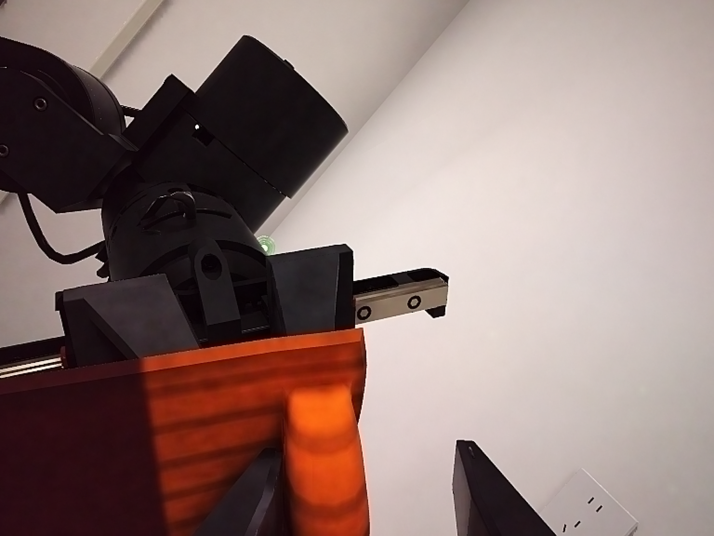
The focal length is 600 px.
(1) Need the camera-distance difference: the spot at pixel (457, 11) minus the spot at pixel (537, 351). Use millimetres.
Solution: 685 mm
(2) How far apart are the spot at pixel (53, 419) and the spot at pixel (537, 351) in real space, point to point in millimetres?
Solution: 806 mm
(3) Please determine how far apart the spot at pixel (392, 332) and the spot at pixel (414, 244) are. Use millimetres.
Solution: 190 mm
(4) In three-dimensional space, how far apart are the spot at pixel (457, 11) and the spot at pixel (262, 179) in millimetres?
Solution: 1438 mm
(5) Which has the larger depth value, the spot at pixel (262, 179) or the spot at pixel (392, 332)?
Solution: the spot at pixel (392, 332)
